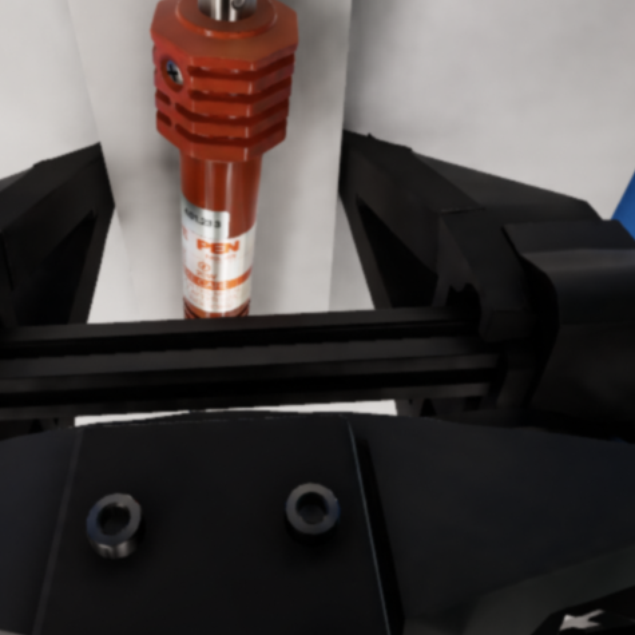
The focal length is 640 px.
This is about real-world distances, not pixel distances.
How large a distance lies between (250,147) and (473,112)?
7.8cm

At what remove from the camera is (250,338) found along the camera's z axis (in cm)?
9.7

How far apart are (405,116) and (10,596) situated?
0.141 meters

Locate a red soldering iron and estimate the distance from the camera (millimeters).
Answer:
(239, 84), 101 millimeters

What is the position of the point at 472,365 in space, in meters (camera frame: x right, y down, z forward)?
(0.022, 0.007, 0.095)

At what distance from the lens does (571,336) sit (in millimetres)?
85

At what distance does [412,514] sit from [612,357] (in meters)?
0.042

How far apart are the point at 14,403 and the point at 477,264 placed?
2.75 inches

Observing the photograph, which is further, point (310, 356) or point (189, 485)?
point (310, 356)

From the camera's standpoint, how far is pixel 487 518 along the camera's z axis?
2.52 inches

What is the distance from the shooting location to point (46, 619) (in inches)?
1.90

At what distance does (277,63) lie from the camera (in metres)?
0.105

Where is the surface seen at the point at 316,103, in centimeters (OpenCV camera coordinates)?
(0.0, -4.6, 13.5)

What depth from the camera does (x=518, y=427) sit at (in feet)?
0.288

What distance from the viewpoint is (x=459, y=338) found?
9.5cm

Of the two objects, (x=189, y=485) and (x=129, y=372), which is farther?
(x=129, y=372)

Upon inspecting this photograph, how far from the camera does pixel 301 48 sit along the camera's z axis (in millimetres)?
124

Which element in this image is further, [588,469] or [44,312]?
[44,312]
